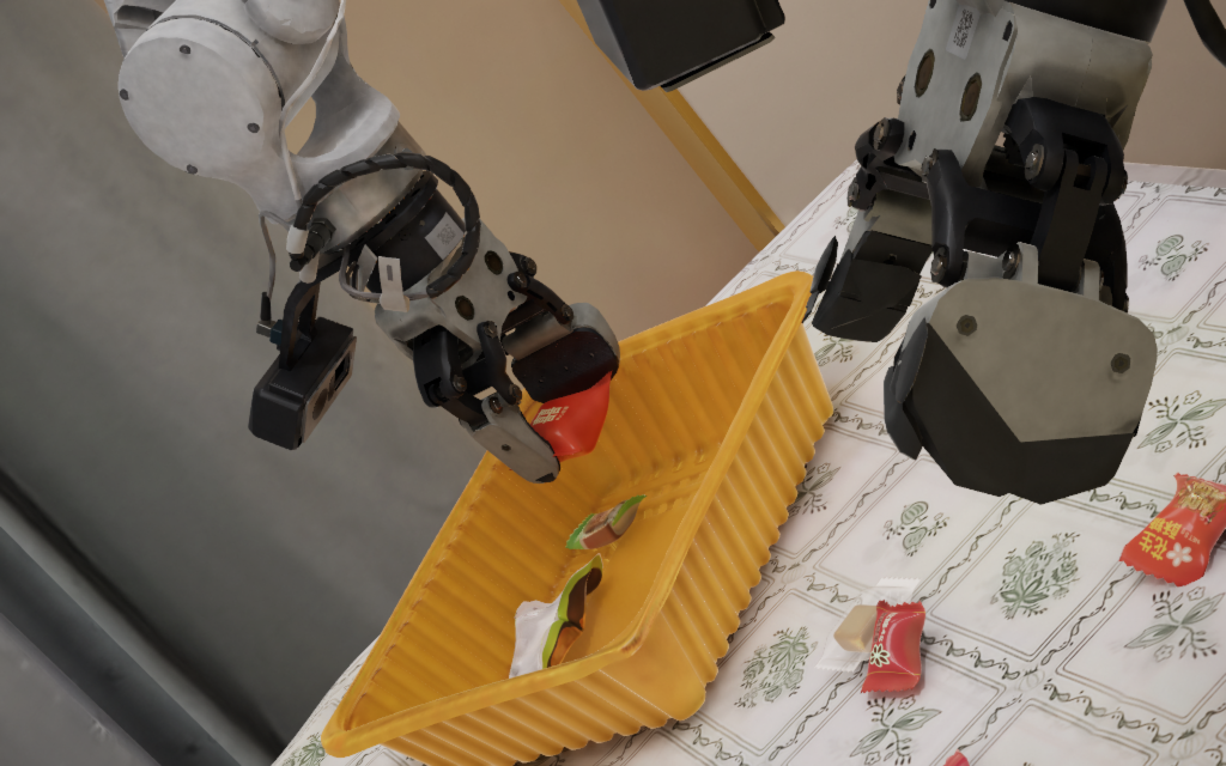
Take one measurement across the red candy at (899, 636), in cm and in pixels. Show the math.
Real size ≈ 3.8 cm
Endpoints: (889, 691), (906, 602)
Size in the image = √((906 − 889)² + (691 − 602)²) = 91 px
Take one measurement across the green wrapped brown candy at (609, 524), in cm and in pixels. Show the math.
Real size ≈ 4.0 cm
Endpoints: (566, 542), (635, 514)
Size in the image = √((635 − 566)² + (542 − 514)²) = 74 px
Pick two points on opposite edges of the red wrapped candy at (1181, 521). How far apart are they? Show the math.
Real size ≈ 4.2 cm
Endpoints: (1155, 578), (1202, 478)
Size in the image = √((1202 − 1155)² + (578 − 478)²) = 110 px
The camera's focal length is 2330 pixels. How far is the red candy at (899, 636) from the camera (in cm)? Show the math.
Distance from the camera = focal length × real size ÷ size in the image = 2330 × 3.8 ÷ 91 = 97.3 cm
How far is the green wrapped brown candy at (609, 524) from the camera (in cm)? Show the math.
Distance from the camera = focal length × real size ÷ size in the image = 2330 × 4.0 ÷ 74 = 125.9 cm
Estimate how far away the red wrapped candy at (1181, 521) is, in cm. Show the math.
Distance from the camera = focal length × real size ÷ size in the image = 2330 × 4.2 ÷ 110 = 89.0 cm
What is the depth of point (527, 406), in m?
1.269
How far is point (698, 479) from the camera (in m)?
1.208
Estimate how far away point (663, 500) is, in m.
1.212
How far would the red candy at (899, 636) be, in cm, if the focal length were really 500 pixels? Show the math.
Distance from the camera = focal length × real size ÷ size in the image = 500 × 3.8 ÷ 91 = 20.9 cm
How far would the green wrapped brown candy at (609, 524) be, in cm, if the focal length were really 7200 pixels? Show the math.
Distance from the camera = focal length × real size ÷ size in the image = 7200 × 4.0 ÷ 74 = 389.2 cm
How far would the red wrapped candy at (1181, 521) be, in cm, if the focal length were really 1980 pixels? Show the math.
Distance from the camera = focal length × real size ÷ size in the image = 1980 × 4.2 ÷ 110 = 75.6 cm
